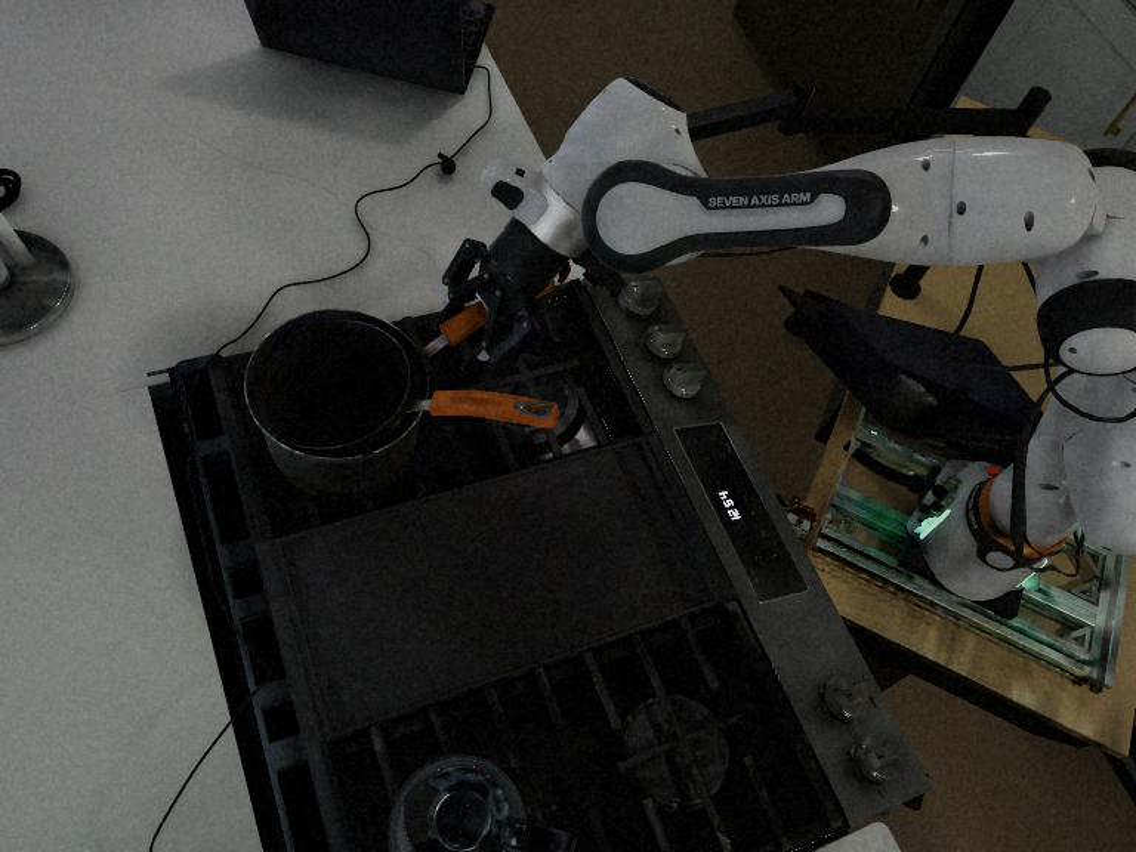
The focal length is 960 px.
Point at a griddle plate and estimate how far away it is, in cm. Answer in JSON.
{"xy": [419, 567], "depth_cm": 107.1}
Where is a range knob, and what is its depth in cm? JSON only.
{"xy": [848, 701], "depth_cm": 105.4}
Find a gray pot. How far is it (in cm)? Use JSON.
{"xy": [366, 477], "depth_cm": 104.2}
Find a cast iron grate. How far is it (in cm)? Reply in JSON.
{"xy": [800, 747], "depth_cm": 102.9}
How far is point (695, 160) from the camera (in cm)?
92.1
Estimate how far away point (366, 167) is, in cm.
139.7
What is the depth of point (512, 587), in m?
1.075
